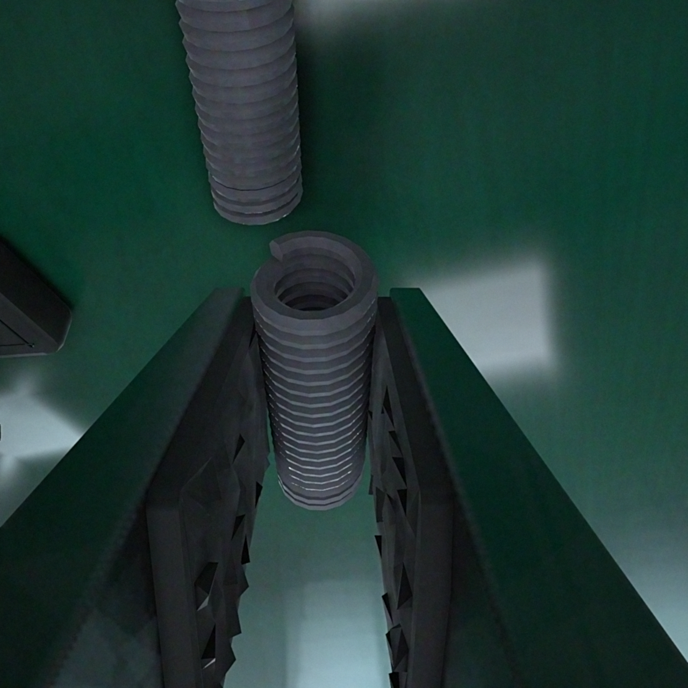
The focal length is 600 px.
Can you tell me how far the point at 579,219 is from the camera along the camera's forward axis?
10.5cm

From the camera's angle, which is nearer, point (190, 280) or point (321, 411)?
point (321, 411)

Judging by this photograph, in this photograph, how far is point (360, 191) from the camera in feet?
0.327

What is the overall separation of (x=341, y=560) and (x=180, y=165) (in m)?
0.188

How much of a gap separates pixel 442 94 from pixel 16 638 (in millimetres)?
83

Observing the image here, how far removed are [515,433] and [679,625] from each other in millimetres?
377

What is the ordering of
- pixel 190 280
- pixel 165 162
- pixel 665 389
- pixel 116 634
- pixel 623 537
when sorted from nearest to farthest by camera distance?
pixel 116 634
pixel 165 162
pixel 190 280
pixel 665 389
pixel 623 537

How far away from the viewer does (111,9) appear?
7.7 centimetres

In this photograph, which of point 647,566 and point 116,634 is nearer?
point 116,634

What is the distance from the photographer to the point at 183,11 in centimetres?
6.7

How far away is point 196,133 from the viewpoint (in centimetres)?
9.1

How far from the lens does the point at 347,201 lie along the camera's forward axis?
0.101 m

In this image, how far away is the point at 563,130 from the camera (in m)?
0.092

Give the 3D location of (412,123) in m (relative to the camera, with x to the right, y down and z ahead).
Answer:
(0.010, -0.033, 0.090)

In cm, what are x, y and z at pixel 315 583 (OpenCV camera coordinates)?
(-1.2, 10.6, 26.4)

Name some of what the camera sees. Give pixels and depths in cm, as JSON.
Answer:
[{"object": "grey coil spring", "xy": [314, 347], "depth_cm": 6.1}]

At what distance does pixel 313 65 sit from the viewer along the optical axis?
0.083m

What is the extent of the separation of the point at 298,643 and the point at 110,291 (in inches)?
11.79
